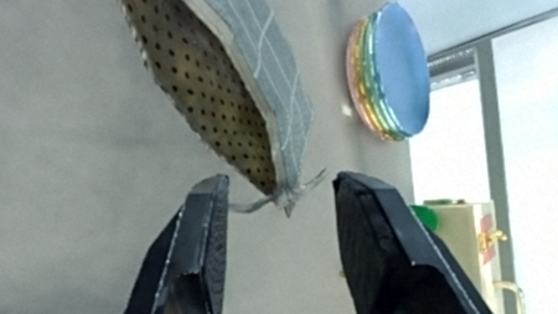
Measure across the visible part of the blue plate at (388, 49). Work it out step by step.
True span: about 19.2 cm
Opposite edges: (389, 1), (412, 136)
Span in pixels = sqrt((412 - 389)^2 + (136 - 1)^2) = 137 px
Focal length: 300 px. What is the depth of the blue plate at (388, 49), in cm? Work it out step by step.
Distance = focal length * true span / span in pixels = 300 * 19.2 / 137 = 42.0 cm
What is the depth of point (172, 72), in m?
0.150
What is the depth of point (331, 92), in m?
0.416
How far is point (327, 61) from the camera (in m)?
0.415
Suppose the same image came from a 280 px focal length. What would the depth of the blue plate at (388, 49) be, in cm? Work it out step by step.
Distance = focal length * true span / span in pixels = 280 * 19.2 / 137 = 39.2 cm
